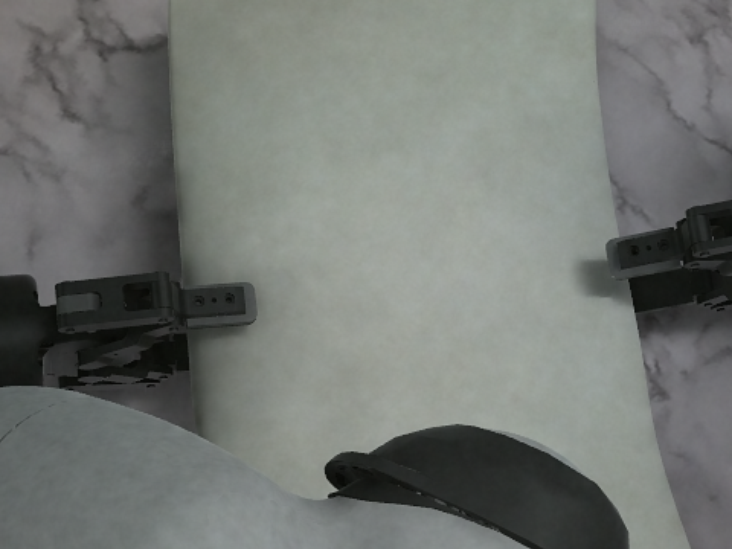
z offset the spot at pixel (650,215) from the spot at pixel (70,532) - 0.470m
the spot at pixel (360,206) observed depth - 0.993m
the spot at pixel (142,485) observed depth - 0.635m
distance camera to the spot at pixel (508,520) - 0.651m
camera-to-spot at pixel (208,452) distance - 0.658m
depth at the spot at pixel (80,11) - 1.159m
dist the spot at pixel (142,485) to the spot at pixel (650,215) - 0.542m
